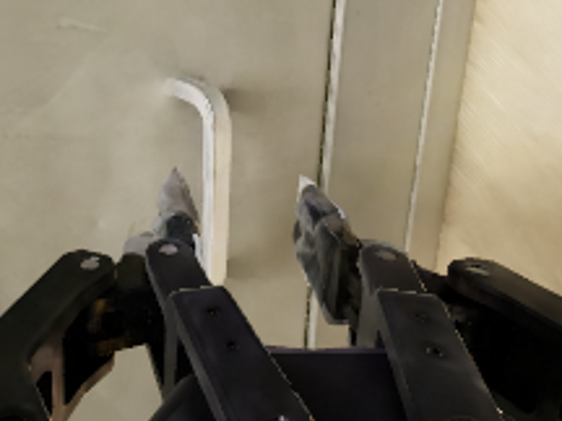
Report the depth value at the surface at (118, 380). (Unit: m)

0.236

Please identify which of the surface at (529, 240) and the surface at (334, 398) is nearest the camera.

surface at (334, 398)

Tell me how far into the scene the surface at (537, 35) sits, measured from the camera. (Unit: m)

0.324

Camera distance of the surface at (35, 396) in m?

0.078

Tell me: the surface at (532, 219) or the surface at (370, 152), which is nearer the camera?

surface at (370, 152)

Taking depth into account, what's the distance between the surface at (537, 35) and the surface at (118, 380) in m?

0.295

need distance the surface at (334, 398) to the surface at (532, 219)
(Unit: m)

0.297

